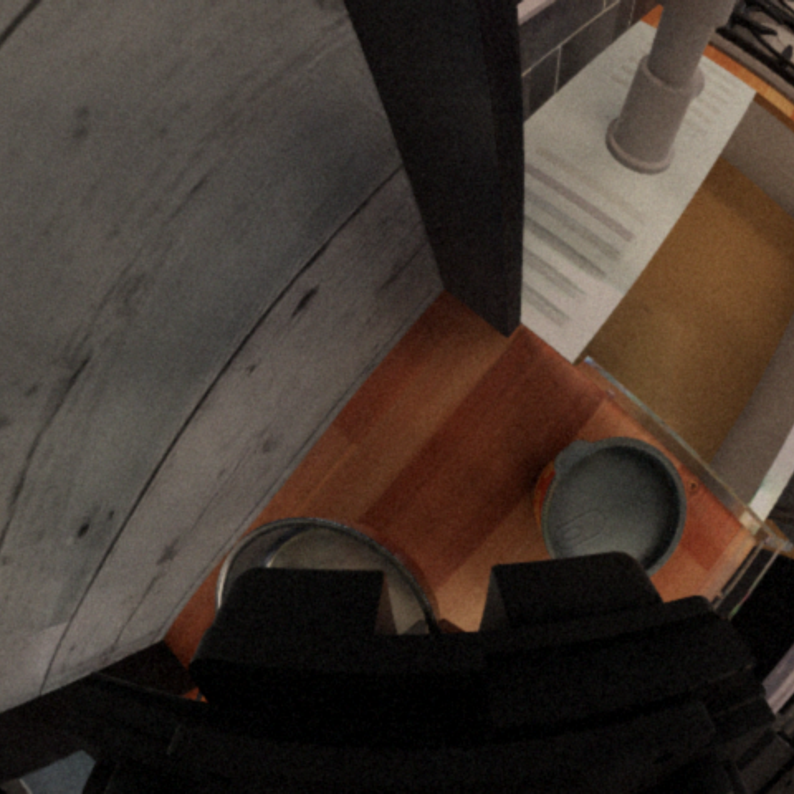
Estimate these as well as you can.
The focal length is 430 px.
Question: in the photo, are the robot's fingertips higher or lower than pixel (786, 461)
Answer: lower

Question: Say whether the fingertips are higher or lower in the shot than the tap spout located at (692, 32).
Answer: lower

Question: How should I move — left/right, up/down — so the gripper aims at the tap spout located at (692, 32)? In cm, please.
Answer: right by 12.3 centimetres and up by 25.1 centimetres

